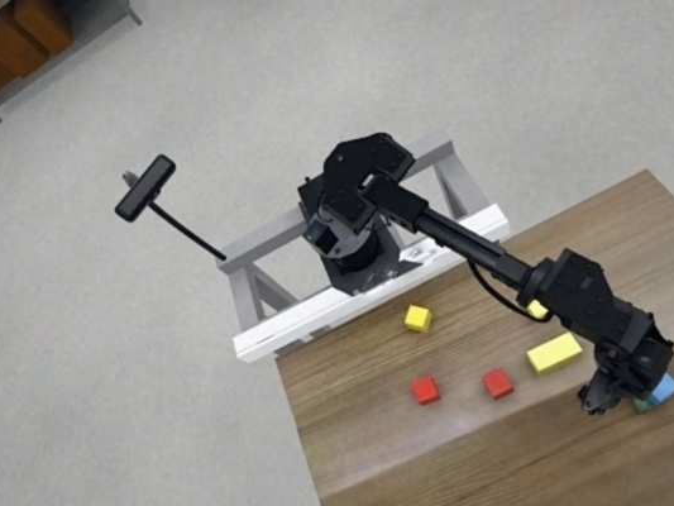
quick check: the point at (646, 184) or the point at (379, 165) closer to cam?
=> the point at (379, 165)
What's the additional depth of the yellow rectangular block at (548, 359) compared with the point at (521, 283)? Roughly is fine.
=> about 21 centimetres
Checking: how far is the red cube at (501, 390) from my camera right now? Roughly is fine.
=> about 64 centimetres
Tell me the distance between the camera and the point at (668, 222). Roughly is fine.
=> about 68 centimetres
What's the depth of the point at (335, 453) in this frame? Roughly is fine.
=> about 72 centimetres
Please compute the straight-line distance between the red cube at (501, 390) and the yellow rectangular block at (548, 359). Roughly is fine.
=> about 7 centimetres
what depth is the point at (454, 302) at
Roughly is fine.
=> about 75 centimetres
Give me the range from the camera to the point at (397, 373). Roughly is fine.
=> about 73 centimetres
